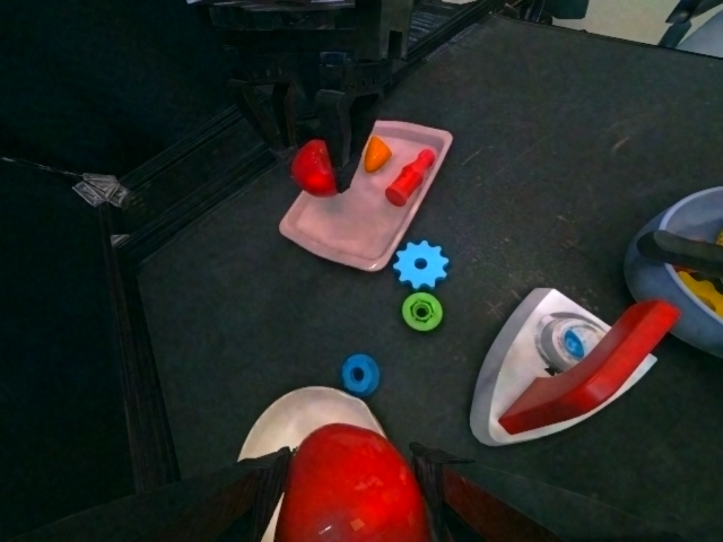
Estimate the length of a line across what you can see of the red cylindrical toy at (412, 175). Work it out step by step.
Physical size ≈ 7.5 cm
Opposite edges: (390, 201), (432, 152)
Size in pixels = √((432 − 390)² + (201 − 152)²) = 65 px
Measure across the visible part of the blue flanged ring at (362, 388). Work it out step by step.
Physical size ≈ 3.3 cm
Opposite edges: (341, 376), (379, 376)
Size in pixels = 379 − 341 = 38 px
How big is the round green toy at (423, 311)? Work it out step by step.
Physical size ≈ 3.4 cm
Opposite edges: (402, 311), (441, 311)
Size in pixels = 441 − 402 = 39 px
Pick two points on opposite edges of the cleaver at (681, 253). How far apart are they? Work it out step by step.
Physical size ≈ 1.7 cm
Opposite edges: (678, 266), (685, 238)
Size in pixels = √((685 − 678)² + (266 − 238)²) = 29 px
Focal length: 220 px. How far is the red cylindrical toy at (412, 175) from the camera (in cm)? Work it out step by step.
Distance from the camera = focal length × physical size / size in pixels = 220 × 7.5 / 65 = 25.4 cm
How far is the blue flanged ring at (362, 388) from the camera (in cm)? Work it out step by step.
Distance from the camera = focal length × physical size / size in pixels = 220 × 3.3 / 38 = 19.1 cm
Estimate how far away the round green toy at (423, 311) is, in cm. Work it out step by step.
Distance from the camera = focal length × physical size / size in pixels = 220 × 3.4 / 39 = 19.2 cm
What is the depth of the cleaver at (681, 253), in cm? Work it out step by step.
Distance from the camera = focal length × physical size / size in pixels = 220 × 1.7 / 29 = 12.9 cm
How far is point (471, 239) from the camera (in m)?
0.23
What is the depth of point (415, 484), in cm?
7.4
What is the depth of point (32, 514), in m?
0.14
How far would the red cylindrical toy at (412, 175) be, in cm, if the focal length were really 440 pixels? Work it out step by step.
Distance from the camera = focal length × physical size / size in pixels = 440 × 7.5 / 65 = 50.8 cm
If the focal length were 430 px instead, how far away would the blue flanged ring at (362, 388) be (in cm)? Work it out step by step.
Distance from the camera = focal length × physical size / size in pixels = 430 × 3.3 / 38 = 37.3 cm
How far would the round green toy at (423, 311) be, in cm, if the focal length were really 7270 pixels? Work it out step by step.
Distance from the camera = focal length × physical size / size in pixels = 7270 × 3.4 / 39 = 633.8 cm
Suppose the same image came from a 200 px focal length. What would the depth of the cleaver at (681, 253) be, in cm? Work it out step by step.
Distance from the camera = focal length × physical size / size in pixels = 200 × 1.7 / 29 = 11.7 cm
